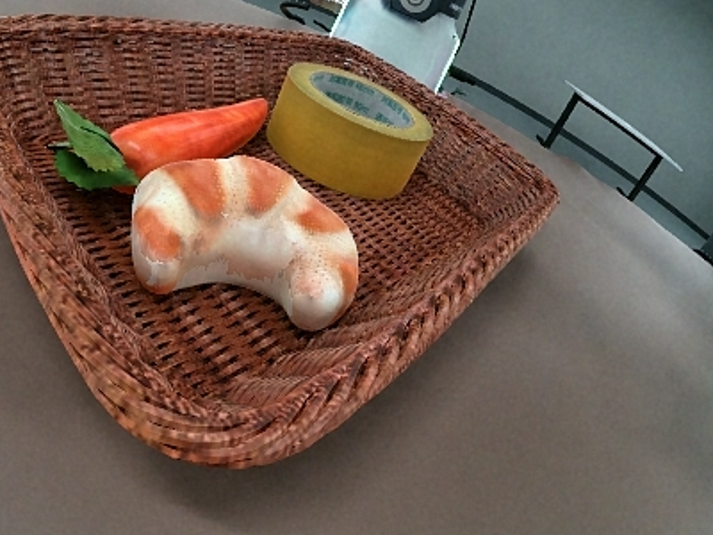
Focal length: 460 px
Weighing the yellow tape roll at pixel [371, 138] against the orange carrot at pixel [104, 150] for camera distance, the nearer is the orange carrot.
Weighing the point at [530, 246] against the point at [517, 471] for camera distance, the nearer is the point at [517, 471].
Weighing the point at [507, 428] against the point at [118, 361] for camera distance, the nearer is the point at [118, 361].
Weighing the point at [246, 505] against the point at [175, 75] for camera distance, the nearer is the point at [246, 505].
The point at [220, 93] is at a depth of 28.5 centimeters.
